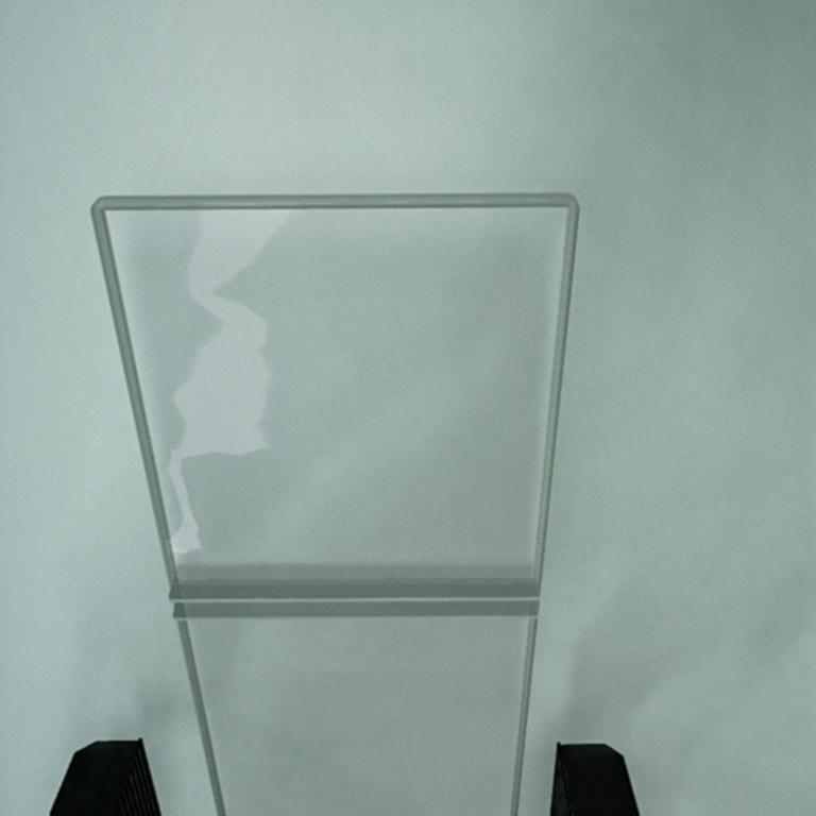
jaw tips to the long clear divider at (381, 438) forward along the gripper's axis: 0.6 centimetres
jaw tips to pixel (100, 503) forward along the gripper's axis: 1.1 centimetres
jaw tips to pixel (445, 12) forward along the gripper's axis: 1.1 centimetres
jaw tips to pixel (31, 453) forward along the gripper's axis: 1.1 centimetres
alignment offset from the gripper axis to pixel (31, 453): 3.9 centimetres to the left, 4.7 centimetres up
